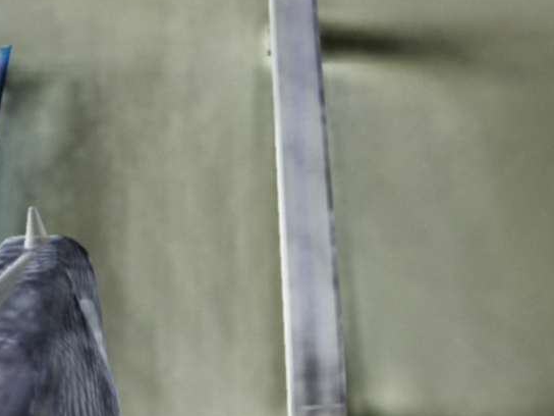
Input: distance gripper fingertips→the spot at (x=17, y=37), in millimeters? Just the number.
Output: 139
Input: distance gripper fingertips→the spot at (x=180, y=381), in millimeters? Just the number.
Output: 81
